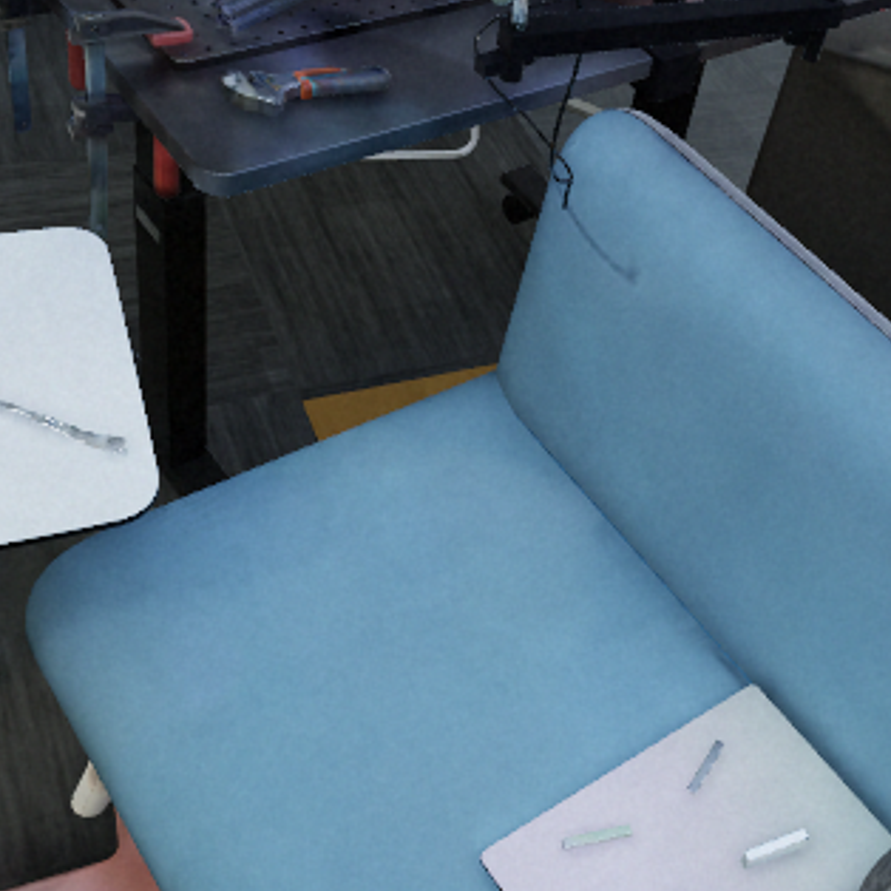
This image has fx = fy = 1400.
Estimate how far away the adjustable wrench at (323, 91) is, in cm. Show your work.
Actual size ≈ 15.2 cm
Edge pixels: (221, 96), (385, 89)
Apparent size = √((385 − 221)² + (96 − 89)²) = 164 px
Depth = focal length × actual size / apparent size = 1400 × 15.2 / 164 = 129.8 cm
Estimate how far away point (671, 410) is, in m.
1.287
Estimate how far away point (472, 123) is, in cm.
136.2
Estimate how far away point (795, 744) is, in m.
1.238
